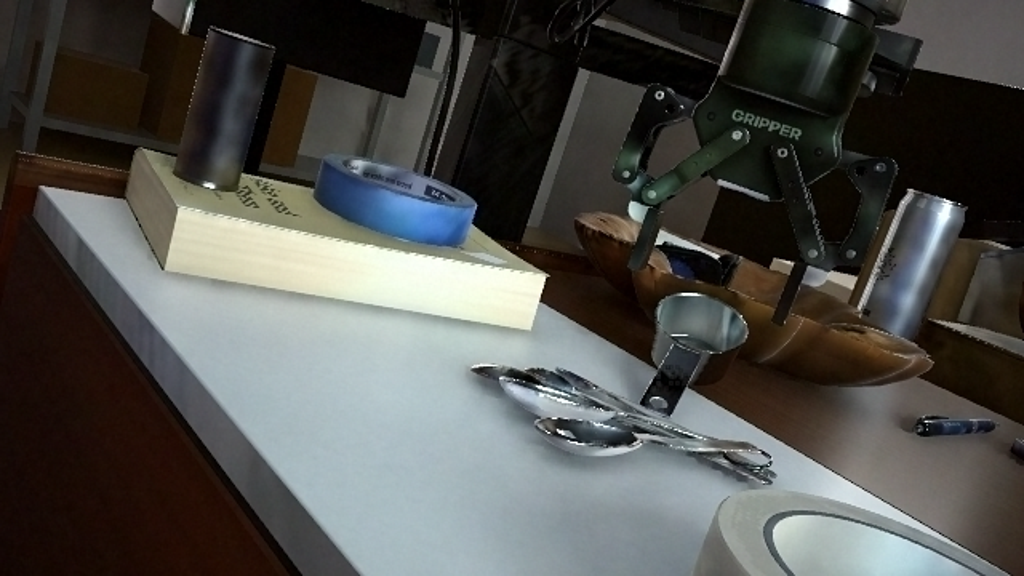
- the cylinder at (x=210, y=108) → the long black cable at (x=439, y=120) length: 15 inches.
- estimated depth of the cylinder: 18 inches.
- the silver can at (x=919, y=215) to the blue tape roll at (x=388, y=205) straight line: 21 inches.
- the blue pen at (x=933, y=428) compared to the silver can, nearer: The blue pen.
